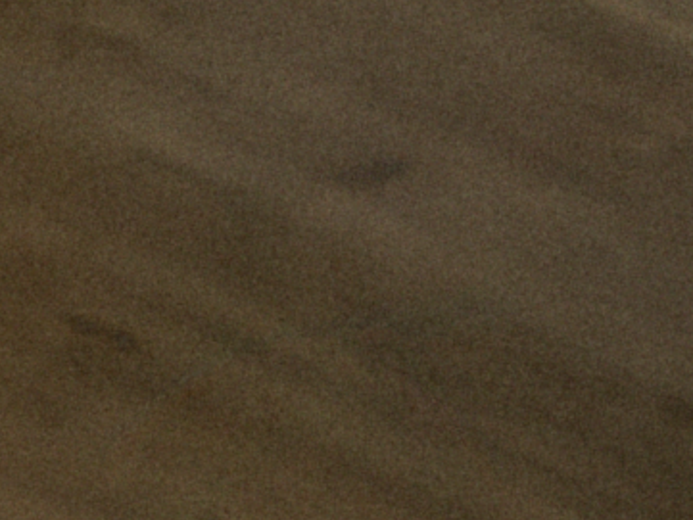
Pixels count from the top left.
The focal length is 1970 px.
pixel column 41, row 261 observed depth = 34 centimetres.
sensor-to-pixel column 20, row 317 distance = 34 centimetres.
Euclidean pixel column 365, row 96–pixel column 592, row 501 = 8 centimetres.
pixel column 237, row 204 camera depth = 34 centimetres.
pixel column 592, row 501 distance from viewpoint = 34 centimetres.
